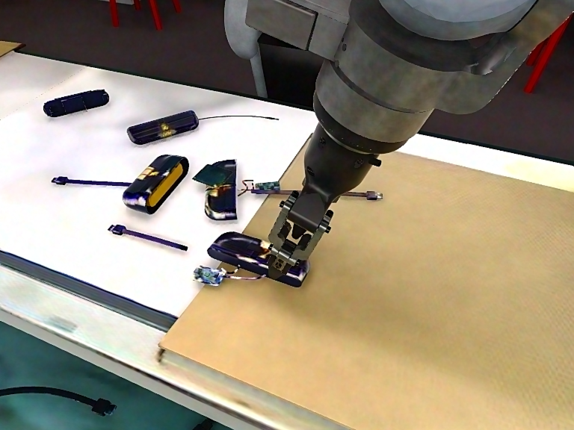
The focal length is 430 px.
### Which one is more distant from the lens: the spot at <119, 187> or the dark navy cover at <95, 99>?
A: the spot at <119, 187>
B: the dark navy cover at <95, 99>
B

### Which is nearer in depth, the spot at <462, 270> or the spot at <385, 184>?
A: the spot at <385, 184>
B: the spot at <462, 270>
B

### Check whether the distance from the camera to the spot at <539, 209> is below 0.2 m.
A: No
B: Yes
A

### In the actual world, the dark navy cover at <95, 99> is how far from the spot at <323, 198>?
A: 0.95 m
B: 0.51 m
B

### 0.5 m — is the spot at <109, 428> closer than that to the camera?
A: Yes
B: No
A

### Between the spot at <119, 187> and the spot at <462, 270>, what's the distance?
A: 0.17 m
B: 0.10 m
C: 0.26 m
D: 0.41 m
D

